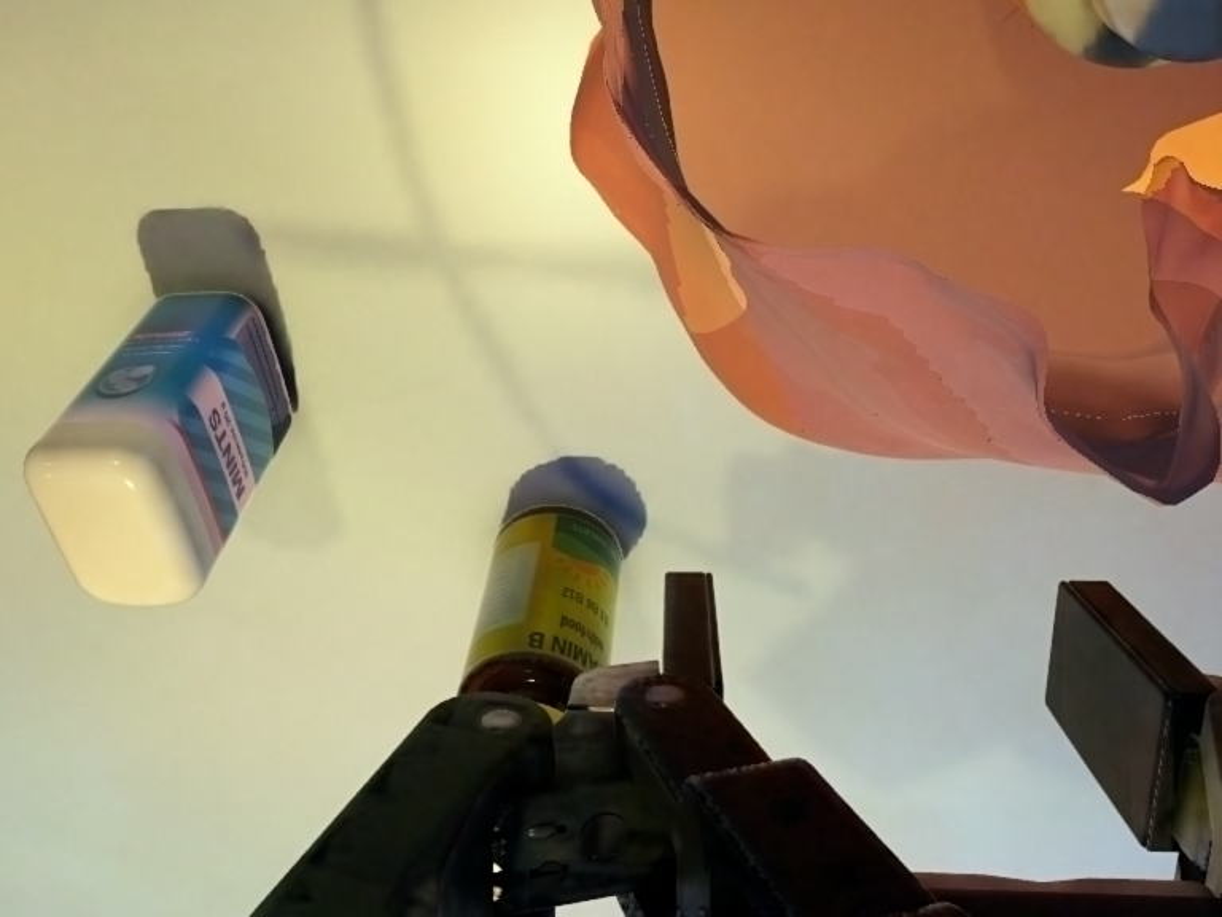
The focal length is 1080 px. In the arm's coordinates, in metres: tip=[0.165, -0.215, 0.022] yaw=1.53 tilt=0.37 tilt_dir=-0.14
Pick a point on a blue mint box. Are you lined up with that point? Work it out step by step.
Blue mint box: pixel (185, 475)
Going straight down, the gripper lands at: (831, 347)
Gap right in the image ≈ -0.172 m
Gap up in the image ≈ -0.060 m
Image right, in the arm's axes = (cos(yaw), sin(yaw)) = (cos(1.53), sin(1.53)) = (0.041, 0.999)
Image up, in the arm's axes = (-sin(yaw), cos(yaw)) = (-0.999, 0.041)
Move = gap right × image right + gap up × image up = -0.172 × (0.041, 0.999) + (-0.060) × (-0.999, 0.041) = (0.053, -0.174) m
Goal = tip + move = (0.165, -0.215) + (0.053, -0.174) = (0.218, -0.389) m
Distance to move = √(0.053² + (-0.174)²) = 0.182 m
Lined up (within 0.02 m)? 0.182 ≥ 0.02, so no
